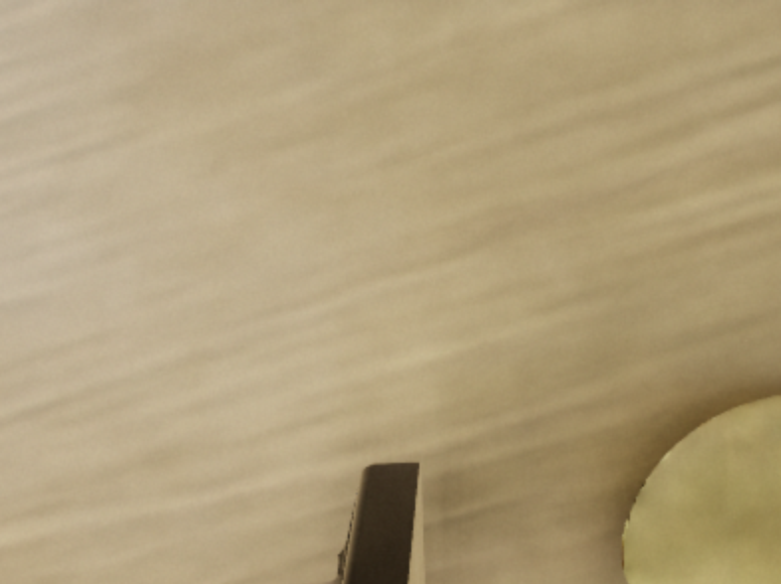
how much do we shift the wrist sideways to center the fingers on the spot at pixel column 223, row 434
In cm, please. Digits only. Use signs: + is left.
6.7
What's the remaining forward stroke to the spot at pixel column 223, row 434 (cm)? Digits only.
0.7
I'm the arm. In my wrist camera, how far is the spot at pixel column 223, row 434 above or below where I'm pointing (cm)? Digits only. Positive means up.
0.6
